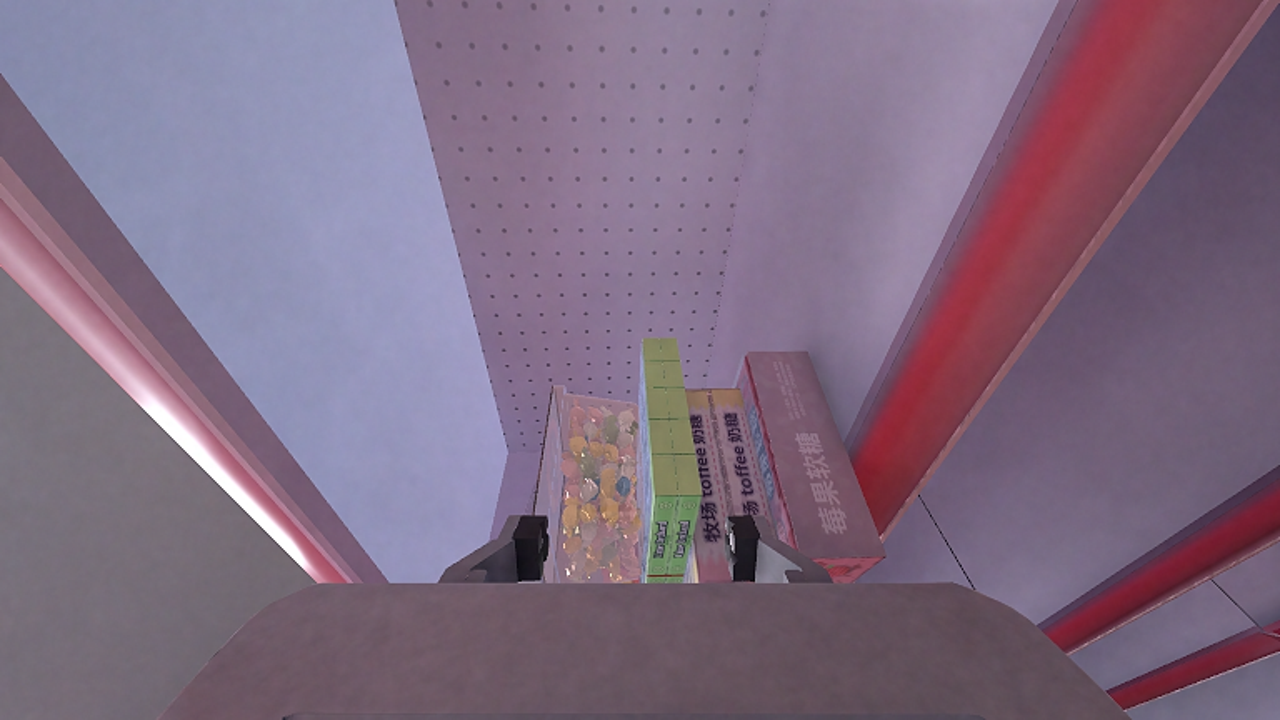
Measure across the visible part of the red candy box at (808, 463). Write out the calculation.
Actual span ~ 4.5 cm
Edges: (763, 481), (844, 450)
Apparent span = sqrt((844 - 763)**2 + (481 - 450)**2) = 87 px
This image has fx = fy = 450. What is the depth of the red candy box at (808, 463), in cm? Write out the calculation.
Depth = focal length * actual span / apparent span = 450 * 4.5 / 87 = 23.3 cm
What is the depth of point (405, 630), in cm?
11.0
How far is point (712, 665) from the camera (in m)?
0.10
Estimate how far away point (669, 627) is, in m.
0.11
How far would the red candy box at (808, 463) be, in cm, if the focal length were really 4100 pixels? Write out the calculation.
Depth = focal length * actual span / apparent span = 4100 * 4.5 / 87 = 212.1 cm
